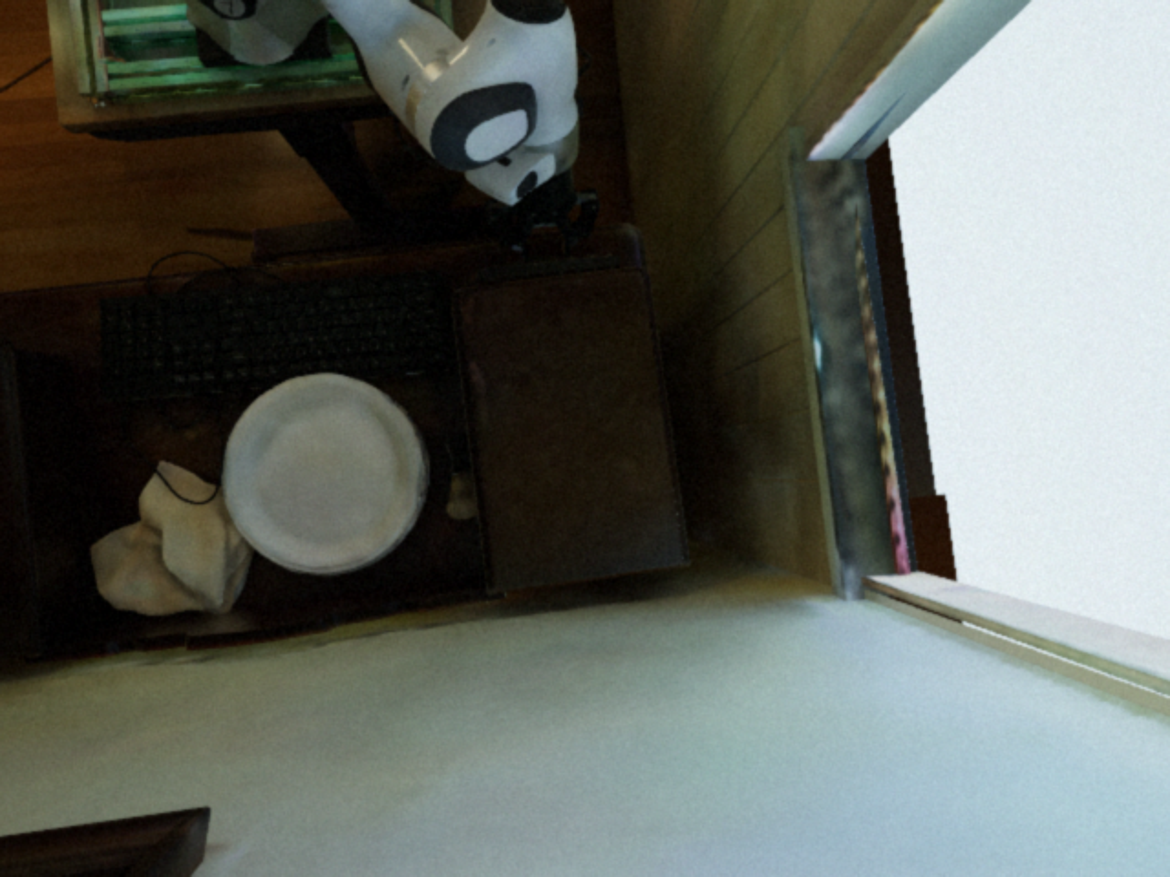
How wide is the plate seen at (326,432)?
25.4 cm.
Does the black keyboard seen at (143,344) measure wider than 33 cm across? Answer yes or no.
No.
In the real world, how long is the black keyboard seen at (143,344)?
44.6 cm.
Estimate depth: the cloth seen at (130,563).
94.7 cm.
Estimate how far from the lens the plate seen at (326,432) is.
99.1 cm.
